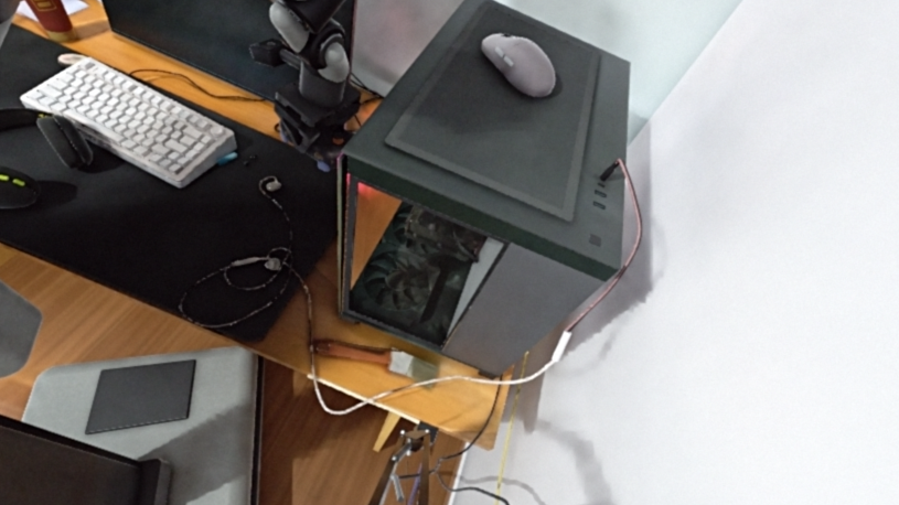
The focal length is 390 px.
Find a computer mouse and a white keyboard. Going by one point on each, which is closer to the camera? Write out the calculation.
Computer mouse: pixel (511, 61), depth ≈ 48.5 cm
White keyboard: pixel (131, 109), depth ≈ 71.8 cm
Comparison: 48.5 < 71.8
Closer to the camera: computer mouse
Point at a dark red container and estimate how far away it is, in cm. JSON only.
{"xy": [43, 10], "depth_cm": 75.8}
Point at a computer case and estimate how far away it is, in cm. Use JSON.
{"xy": [504, 251], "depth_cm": 40.2}
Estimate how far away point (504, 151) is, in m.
0.420
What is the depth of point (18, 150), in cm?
65.5
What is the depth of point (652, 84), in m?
0.854
